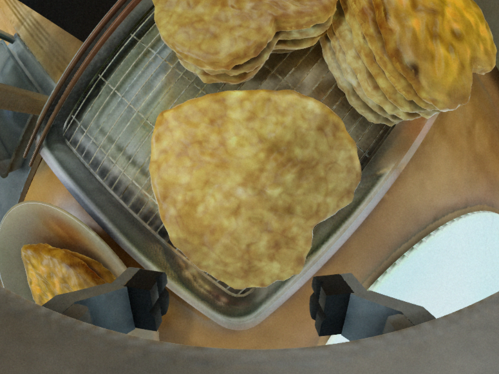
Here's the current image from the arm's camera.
In image terms, is the heart cake at (427, 50) left of the end effector? True or false?
false

Euclidean distance, fingertips → the brown wooden chopsticks at (105, 22)? I need it in millimeters. Use a full sentence.
The gap from the gripper tips to the brown wooden chopsticks at (105, 22) is around 231 mm.

Would moving the gripper 49 mm in its pointing direction leave it still before the point at (232, 79)? True or false?
true

How far do the fingertips need to slide left or right to match up with the wooden chopstick at (86, 63)? I need it in millimeters. Use a full sentence.
Measured sideways from the fingers, the position of the wooden chopstick at (86, 63) is 139 mm to the left.

Where does the point at (415, 122) sit, left or right, with respect to the gripper? Use a full sentence.
The lateral correction needed for the point at (415, 122) is to the right.

Could you tell me how far to the left or right the point at (232, 79) is from the fingers? I need it in millimeters. Use a full sentence.
The left/right displacement of the point at (232, 79) relative to the tool tip is 7 mm to the left.

